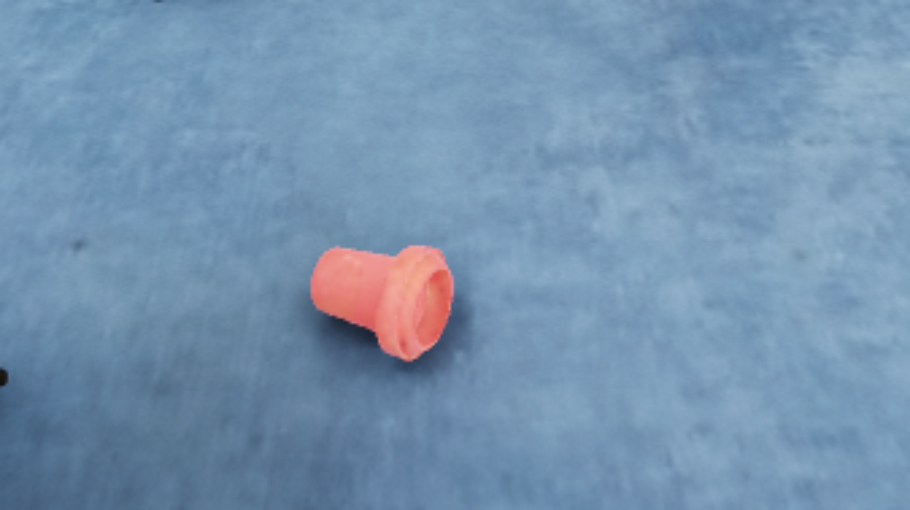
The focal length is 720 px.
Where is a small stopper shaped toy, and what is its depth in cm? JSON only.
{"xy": [400, 290], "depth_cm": 18.4}
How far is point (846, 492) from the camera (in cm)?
17.4
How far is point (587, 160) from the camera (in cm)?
25.8
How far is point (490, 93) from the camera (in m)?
0.287
